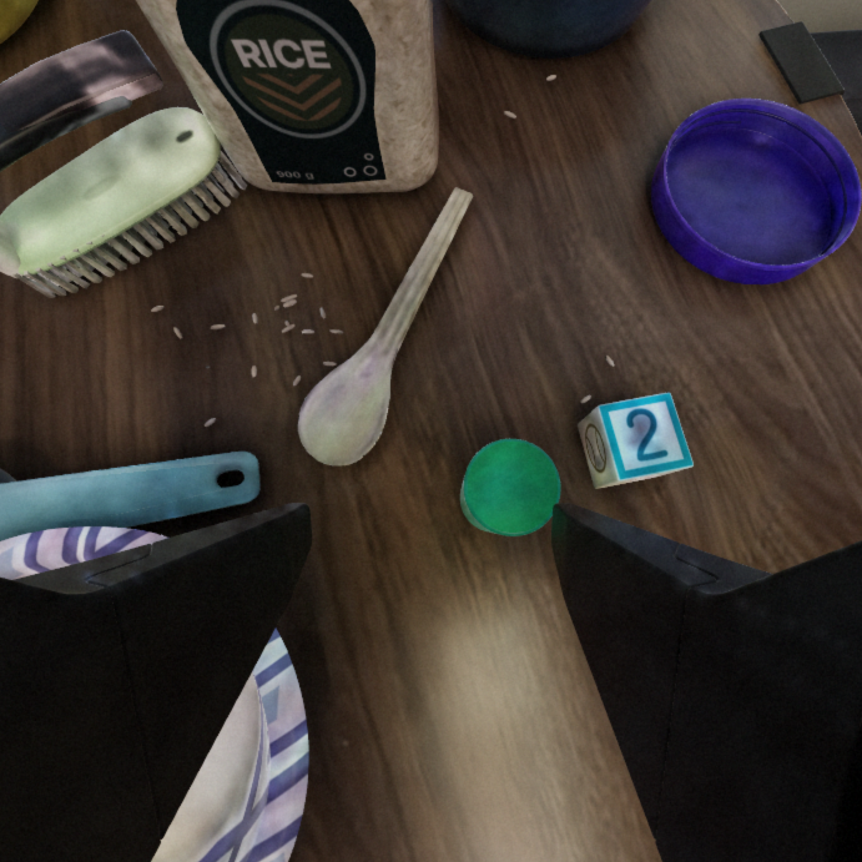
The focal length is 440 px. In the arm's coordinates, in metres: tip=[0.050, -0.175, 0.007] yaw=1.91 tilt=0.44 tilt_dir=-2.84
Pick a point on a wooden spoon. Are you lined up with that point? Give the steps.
Wooden spoon: pixel (361, 413)
Spot straight below the gripper: (442, 529)
Gap right in the image ≈ -0.037 m
Gap up in the image ≈ 0.050 m
Image right, in the arm's axes = (cos(yaw), sin(yaw)) = (cos(1.91), sin(1.91)) = (-0.333, 0.943)
Image up, in the arm's axes = (-sin(yaw), cos(yaw)) = (-0.943, -0.333)
Move = gap right × image right + gap up × image up = -0.037 × (-0.333, 0.943) + 0.050 × (-0.943, -0.333) = (-0.035, -0.052) m
Target = tip + move = (0.050, -0.175) + (-0.035, -0.052) = (0.015, -0.227) m
Length of the move = √((-0.035)² + (-0.052)²) = 0.063 m
Lined up (within 0.02 m)? 0.063 ≥ 0.02, so no
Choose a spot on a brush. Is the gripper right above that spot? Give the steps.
Brush: pixel (61, 233)
Spot straight below the gripper: (442, 529)
Gap right in the image ≈ -0.162 m
Gap up in the image ≈ 0.123 m
Image right, in the arm's axes = (cos(yaw), sin(yaw)) = (cos(1.91), sin(1.91)) = (-0.333, 0.943)
Image up, in the arm's axes = (-sin(yaw), cos(yaw)) = (-0.943, -0.333)
Move = gap right × image right + gap up × image up = -0.162 × (-0.333, 0.943) + 0.123 × (-0.943, -0.333) = (-0.062, -0.194) m
Target = tip + move = (0.050, -0.175) + (-0.062, -0.194) = (-0.012, -0.369) m
Length of the move = √((-0.062)² + (-0.194)²) = 0.204 m
Lined up (within 0.02 m)? 0.204 ≥ 0.02, so no
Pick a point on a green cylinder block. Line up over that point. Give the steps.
Green cylinder block: pixel (520, 492)
Spot straight below the gripper: (442, 529)
Gap right in the image ≈ 0.025 m
Gap up in the image ≈ 0.010 m
Image right, in the arm's axes = (cos(yaw), sin(yaw)) = (cos(1.91), sin(1.91)) = (-0.333, 0.943)
Image up, in the arm's axes = (-sin(yaw), cos(yaw)) = (-0.943, -0.333)
Move = gap right × image right + gap up × image up = 0.025 × (-0.333, 0.943) + 0.010 × (-0.943, -0.333) = (-0.018, 0.020) m
Target = tip + move = (0.050, -0.175) + (-0.018, 0.020) = (0.032, -0.155) m
Length of the move = √((-0.018)² + 0.020²) = 0.027 m
Lined up to begin with (within 0.02 m)? 0.027 ≥ 0.02, so no
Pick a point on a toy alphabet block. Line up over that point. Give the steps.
Toy alphabet block: pixel (638, 435)
Spot straight below the gripper: (442, 529)
Gap right in the image ≈ 0.073 m
Gap up in the image ≈ 0.034 m
Image right, in the arm's axes = (cos(yaw), sin(yaw)) = (cos(1.91), sin(1.91)) = (-0.333, 0.943)
Image up, in the arm's axes = (-sin(yaw), cos(yaw)) = (-0.943, -0.333)
Move = gap right × image right + gap up × image up = 0.073 × (-0.333, 0.943) + 0.034 × (-0.943, -0.333) = (-0.056, 0.058) m
Target = tip + move = (0.050, -0.175) + (-0.056, 0.058) = (-0.006, -0.117) m
Length of the move = √((-0.056)² + 0.058²) = 0.081 m
Lined up to begin with (within 0.02 m)? 0.081 ≥ 0.02, so no
